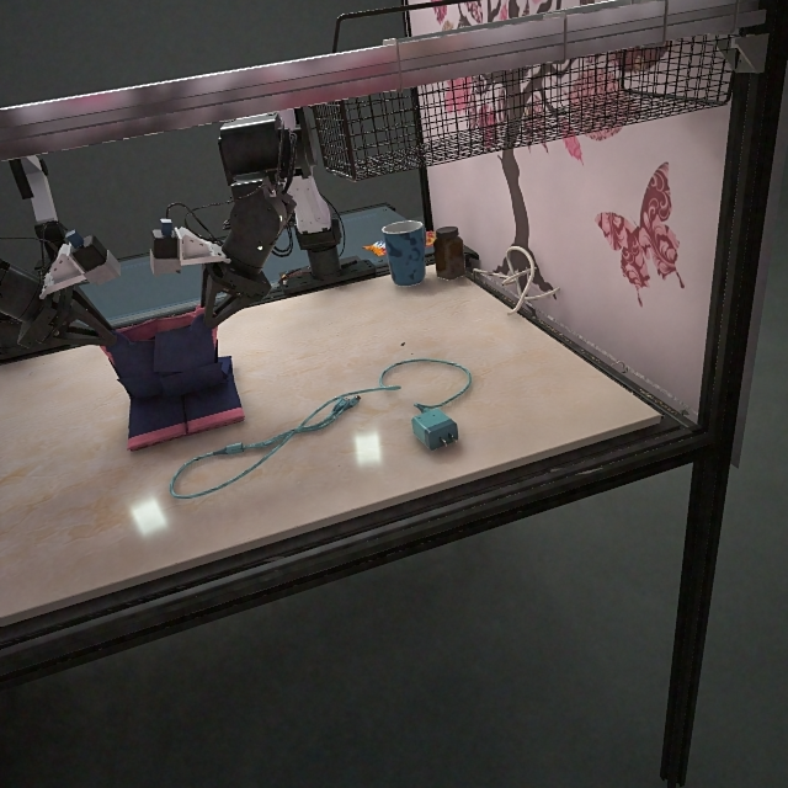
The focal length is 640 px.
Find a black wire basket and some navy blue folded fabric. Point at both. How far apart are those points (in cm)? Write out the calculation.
Black wire basket: pixel (382, 158), depth ≈ 64.5 cm
Navy blue folded fabric: pixel (161, 358), depth ≈ 85.9 cm
Offset across the image ≈ 35.6 cm
Depth offset = 85.9 - 64.5 = 21.4 cm
Total distance = √(offset across the image² + depth offset²) = √(35.6² + 21.4²) = 41.5 cm
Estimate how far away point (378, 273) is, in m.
1.345
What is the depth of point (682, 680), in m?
0.965
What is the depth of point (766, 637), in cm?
133.9
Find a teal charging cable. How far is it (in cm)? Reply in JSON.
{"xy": [232, 450], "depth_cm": 80.9}
